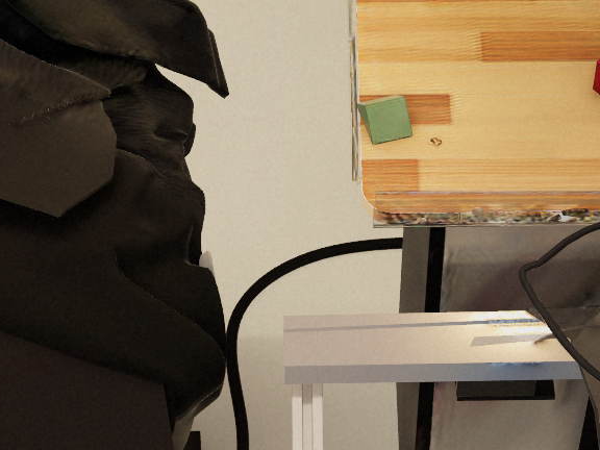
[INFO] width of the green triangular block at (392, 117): 3 cm.
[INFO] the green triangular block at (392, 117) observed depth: 156 cm.
